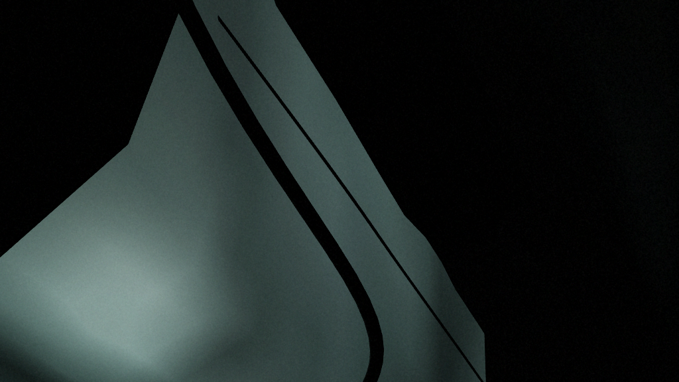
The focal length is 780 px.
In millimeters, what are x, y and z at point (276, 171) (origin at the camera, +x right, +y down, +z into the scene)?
(-45, -14, 557)

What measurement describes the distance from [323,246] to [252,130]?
0.369ft

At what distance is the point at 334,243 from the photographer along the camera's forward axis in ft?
1.965

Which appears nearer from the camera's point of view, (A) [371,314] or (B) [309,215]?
(B) [309,215]

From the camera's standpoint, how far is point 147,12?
93.7 centimetres

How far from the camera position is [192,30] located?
50.2cm

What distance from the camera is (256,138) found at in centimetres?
54.2

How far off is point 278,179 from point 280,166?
11mm

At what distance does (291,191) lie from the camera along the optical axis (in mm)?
568

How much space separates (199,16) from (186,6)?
0.036ft

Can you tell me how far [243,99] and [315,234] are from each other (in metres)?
0.122

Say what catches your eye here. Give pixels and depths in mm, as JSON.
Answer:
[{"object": "cord", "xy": [266, 81], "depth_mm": 710}]

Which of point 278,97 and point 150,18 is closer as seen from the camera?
point 278,97

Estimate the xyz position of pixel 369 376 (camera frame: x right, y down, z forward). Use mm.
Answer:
(25, 160, 676)

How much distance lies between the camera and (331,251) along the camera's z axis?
0.600 m

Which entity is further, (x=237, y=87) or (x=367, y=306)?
(x=367, y=306)

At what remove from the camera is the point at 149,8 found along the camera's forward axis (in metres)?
0.932

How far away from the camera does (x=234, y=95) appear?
52.5cm
